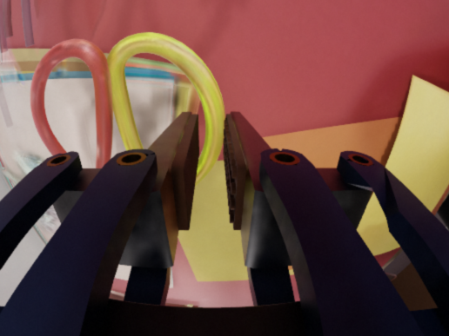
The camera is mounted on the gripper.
(1) Advance the TCP 20 millimetres along its approach direction: would it remain short of the yellow paper sheet at pixel <415, 156>? (yes/no)
Solution: Yes.
(2) How far above or below the gripper's pointing line does the yellow paper sheet at pixel <415, 156> sit in the in-hand camera in millimetres?
Solution: Down: 25 millimetres.
(3) Do I correct left or right to get aligned with the yellow paper sheet at pixel <415, 156>?
Solution: Right.
